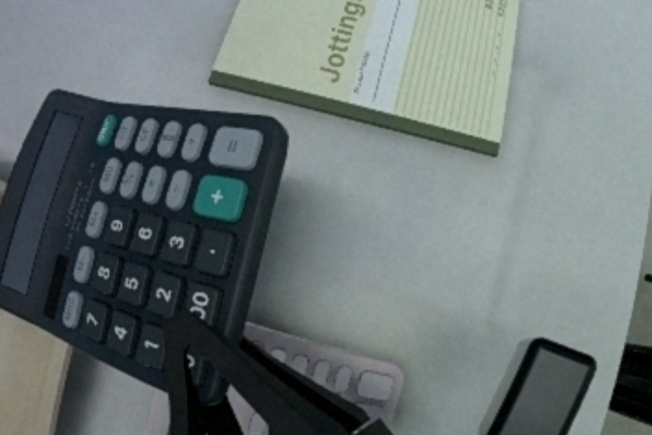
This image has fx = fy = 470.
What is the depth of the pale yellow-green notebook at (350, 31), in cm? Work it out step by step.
Real span: about 21.2 cm
Opposite edges: (239, 3), (511, 72)
Span in pixels = sqrt((511 - 239)^2 + (72 - 3)^2) = 281 px
Distance from the camera = focal length * real span / span in pixels = 470 * 21.2 / 281 = 35.5 cm
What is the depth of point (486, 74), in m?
0.342
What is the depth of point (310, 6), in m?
0.334
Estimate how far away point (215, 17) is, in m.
0.330
